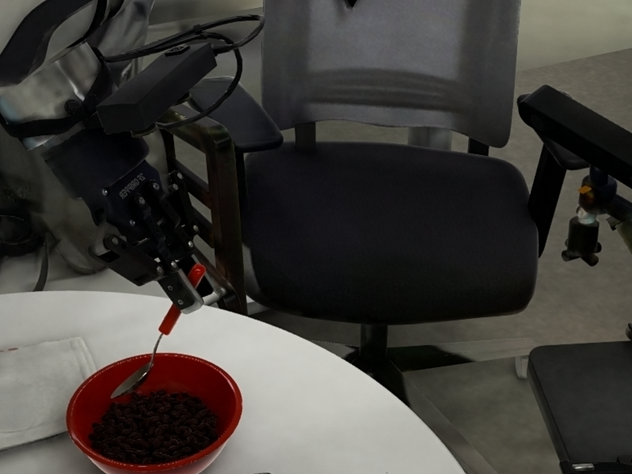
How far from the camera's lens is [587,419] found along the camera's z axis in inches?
38.41

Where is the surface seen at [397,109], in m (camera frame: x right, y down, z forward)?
(0.152, -0.238, 2.024)

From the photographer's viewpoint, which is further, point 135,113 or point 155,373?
point 155,373

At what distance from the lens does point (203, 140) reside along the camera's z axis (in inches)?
58.84

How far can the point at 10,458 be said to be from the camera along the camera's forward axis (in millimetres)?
1031

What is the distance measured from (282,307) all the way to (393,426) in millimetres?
724

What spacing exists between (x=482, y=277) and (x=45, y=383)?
2.799 feet

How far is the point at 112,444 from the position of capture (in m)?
1.01

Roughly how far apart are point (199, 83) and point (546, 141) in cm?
61.4

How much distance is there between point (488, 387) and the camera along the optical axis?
2.25 m

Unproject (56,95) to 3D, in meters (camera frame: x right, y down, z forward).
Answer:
(-0.193, -0.106, 0.809)

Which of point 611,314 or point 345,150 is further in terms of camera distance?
point 611,314

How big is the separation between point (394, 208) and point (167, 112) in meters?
0.50

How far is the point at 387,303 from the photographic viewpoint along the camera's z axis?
1728 mm

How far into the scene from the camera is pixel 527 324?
2425 mm

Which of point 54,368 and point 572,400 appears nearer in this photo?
point 572,400

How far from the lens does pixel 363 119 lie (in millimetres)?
2055
